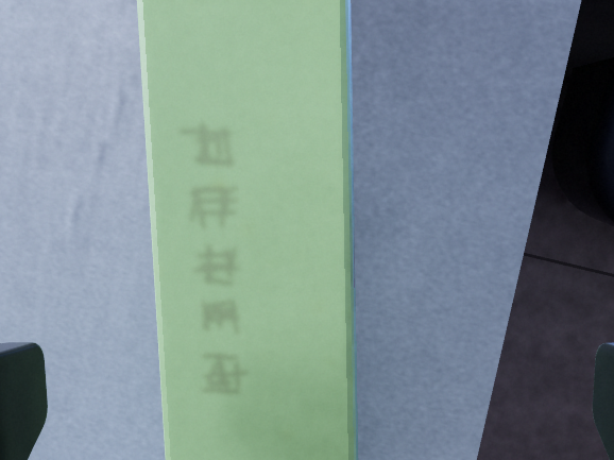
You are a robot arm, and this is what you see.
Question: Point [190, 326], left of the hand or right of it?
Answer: Left.

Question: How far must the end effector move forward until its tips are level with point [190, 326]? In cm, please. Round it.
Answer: 2 centimetres.

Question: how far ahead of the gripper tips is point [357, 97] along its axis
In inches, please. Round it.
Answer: 7 inches.

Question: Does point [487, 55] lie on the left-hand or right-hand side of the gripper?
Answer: Right.

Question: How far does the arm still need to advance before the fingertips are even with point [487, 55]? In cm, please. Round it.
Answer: 17 centimetres.

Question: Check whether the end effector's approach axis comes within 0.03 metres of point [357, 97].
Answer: No.

